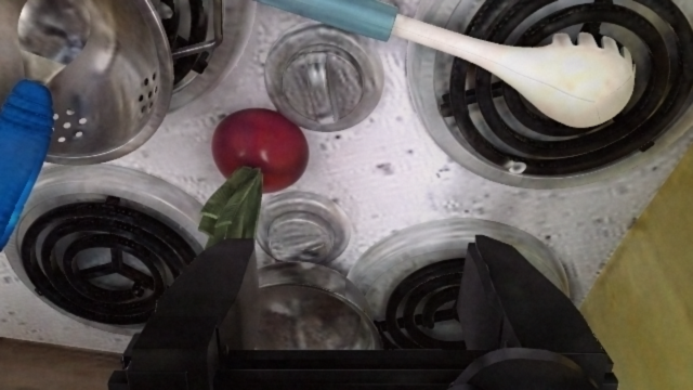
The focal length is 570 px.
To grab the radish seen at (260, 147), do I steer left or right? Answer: Pretty sure it's left.
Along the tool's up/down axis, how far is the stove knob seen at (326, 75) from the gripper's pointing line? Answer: Shift 0.035 m up to line up.
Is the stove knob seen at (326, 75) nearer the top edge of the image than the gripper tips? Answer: Yes.
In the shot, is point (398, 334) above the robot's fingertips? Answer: No.
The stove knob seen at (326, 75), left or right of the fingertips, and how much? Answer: Around 0.012 m left.
